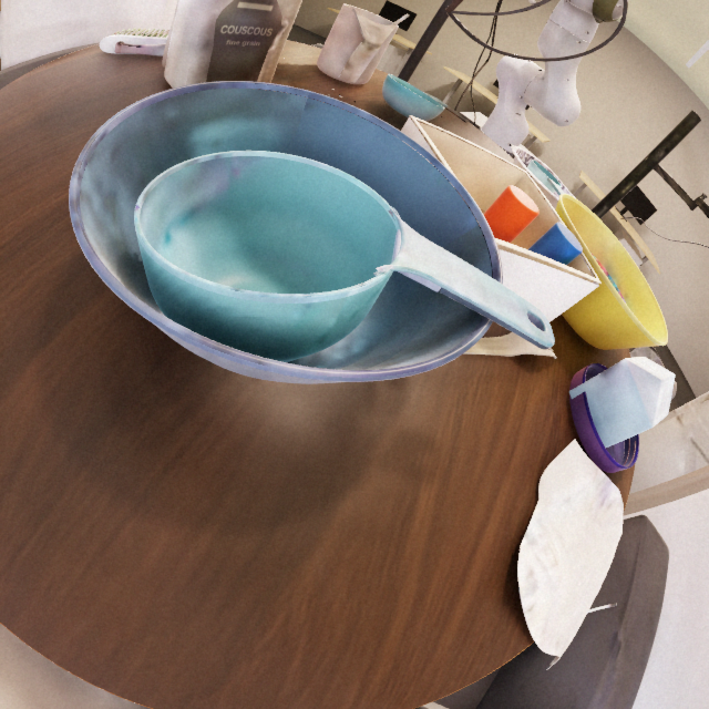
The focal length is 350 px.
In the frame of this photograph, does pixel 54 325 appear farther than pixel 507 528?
No

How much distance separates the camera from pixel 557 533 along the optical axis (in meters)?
0.161

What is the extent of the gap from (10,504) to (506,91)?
3.435ft

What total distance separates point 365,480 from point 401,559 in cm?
3.8

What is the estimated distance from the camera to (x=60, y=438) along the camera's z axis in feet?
0.317

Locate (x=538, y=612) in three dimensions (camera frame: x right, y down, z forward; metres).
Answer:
(0.094, 0.132, 0.129)

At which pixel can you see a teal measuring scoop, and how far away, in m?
(419,100), 0.319 m

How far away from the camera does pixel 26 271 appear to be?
114 mm

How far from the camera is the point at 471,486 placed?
0.160m

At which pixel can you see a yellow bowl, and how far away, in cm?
(586, 318), 25.4 cm

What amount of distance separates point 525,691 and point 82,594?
114.9 centimetres

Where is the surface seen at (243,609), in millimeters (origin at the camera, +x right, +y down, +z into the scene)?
(-39, 90, 98)

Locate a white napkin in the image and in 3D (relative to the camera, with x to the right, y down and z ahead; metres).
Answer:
[559,585], at (0.111, 0.124, 0.139)

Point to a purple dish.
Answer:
(620, 461)

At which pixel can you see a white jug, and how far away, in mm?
[356, 47], 320 mm

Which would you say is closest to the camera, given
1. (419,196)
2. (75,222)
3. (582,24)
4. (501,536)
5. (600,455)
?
(75,222)

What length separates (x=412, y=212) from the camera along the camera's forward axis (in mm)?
183

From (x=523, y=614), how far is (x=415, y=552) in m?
0.080

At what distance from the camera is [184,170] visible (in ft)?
0.365

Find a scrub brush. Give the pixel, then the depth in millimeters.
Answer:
(117,44), 217 millimeters

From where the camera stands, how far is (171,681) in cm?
7.2

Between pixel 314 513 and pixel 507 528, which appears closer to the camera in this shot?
pixel 314 513

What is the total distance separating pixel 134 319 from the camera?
131 millimetres
